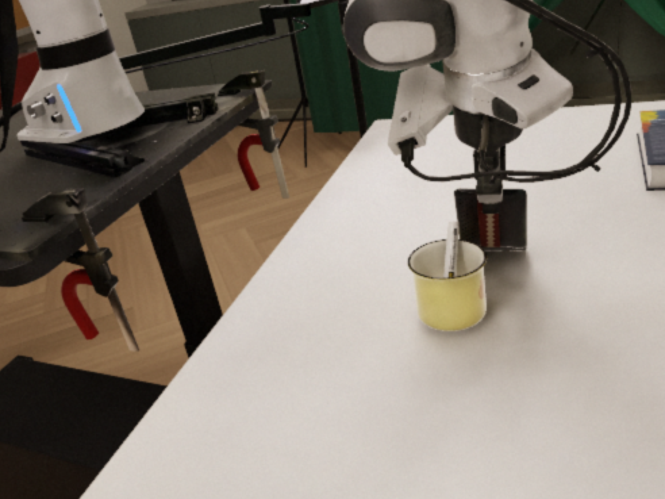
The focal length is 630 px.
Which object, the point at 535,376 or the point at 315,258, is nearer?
the point at 535,376

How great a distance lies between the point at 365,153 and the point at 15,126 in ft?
2.479

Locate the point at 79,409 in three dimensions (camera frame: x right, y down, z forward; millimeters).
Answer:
(-503, 317, 1194)

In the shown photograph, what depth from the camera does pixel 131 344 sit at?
0.861 m

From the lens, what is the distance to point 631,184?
1080 mm

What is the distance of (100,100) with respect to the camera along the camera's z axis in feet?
3.106

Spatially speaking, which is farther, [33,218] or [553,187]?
[553,187]

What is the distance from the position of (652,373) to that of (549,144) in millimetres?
666

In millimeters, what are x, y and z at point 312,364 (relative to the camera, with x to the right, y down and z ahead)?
(-26, 149, 809)

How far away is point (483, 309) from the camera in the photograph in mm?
822

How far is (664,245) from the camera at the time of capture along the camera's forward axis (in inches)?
36.03

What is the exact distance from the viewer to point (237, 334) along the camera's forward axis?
2.927ft

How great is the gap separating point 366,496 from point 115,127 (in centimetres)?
67.0

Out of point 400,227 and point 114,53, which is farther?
point 400,227

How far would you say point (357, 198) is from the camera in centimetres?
121.8

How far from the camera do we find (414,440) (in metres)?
0.675

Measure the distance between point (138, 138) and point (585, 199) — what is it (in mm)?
739

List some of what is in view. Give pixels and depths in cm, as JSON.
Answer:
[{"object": "yellow cup", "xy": [454, 306], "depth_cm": 79.7}]
